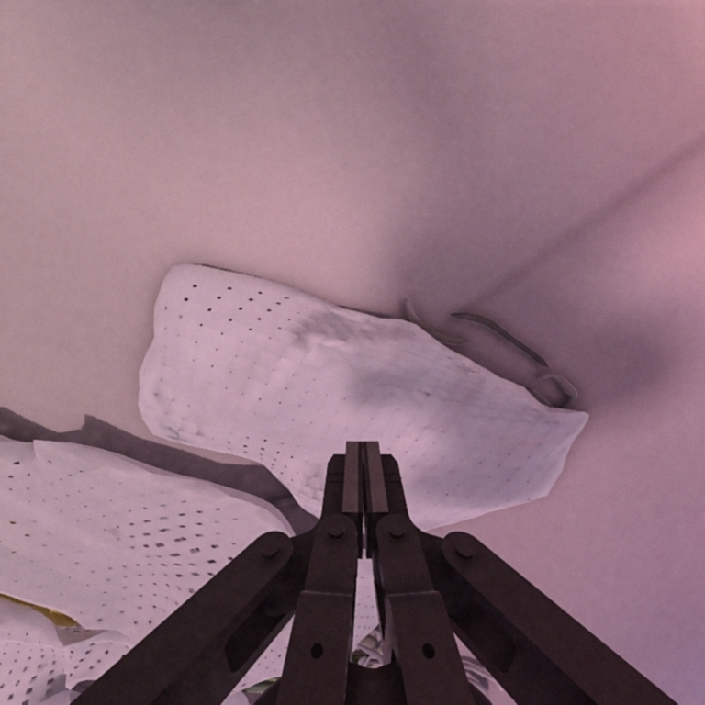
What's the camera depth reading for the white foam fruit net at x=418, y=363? roughly 19.1 centimetres
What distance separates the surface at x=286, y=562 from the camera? roughly 8.5 centimetres
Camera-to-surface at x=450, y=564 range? roughly 8.4 centimetres
